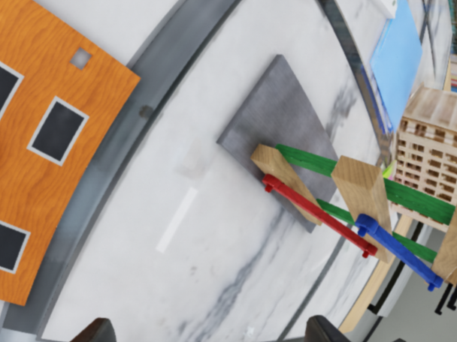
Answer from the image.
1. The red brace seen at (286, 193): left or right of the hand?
Right!
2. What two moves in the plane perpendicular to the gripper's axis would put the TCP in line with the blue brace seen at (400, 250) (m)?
The in-plane displacement from the gripper axis to the blue brace seen at (400, 250) amounts to 0.185m to the right and 0.067m down.
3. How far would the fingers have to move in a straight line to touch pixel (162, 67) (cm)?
Distance is 20.6cm.
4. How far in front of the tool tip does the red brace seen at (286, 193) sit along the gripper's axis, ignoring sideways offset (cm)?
About 22.2cm along the axis.
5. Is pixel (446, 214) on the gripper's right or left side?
Going by the photo, right.
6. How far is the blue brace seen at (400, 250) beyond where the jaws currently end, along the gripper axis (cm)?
11.8cm along the approach axis.
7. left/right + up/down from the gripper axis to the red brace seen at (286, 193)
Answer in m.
It's 0.088m to the right and 0.053m down in the gripper's frame.
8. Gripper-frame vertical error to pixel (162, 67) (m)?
The TCP, moving up or down in the end effector's frame to center on pixel (162, 67), needs to go 0.085m up.
